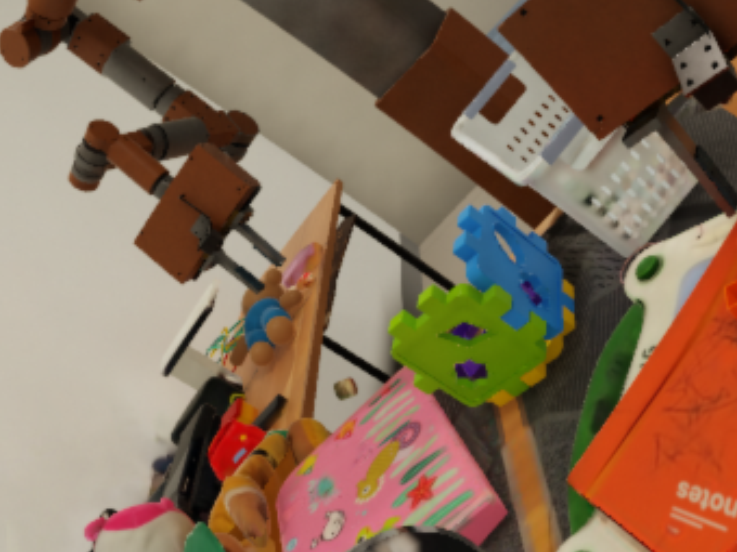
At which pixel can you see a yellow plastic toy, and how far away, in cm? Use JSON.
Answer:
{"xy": [521, 336], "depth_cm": 55.0}

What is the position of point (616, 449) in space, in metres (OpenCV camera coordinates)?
(0.140, 0.097, 0.388)

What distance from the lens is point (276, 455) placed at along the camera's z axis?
0.804 metres

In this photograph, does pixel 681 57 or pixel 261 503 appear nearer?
pixel 681 57

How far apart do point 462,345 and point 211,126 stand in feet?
2.247

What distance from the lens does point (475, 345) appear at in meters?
0.566

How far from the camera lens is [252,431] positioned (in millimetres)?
1118

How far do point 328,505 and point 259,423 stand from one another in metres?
0.528

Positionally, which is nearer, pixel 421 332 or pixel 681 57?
pixel 681 57

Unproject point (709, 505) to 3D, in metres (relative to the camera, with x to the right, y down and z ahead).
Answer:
(0.161, 0.106, 0.306)

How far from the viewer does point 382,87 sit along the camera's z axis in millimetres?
987

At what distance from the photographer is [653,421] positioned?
0.375 meters

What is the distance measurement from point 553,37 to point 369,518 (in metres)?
0.409

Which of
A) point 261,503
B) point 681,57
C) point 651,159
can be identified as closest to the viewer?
point 681,57

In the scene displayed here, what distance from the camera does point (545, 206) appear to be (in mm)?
1045

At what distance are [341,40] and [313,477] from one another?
56.9 centimetres

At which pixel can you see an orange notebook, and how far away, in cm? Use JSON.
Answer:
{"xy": [694, 392], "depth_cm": 36.0}

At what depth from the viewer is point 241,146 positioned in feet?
3.915

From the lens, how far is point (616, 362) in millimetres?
470
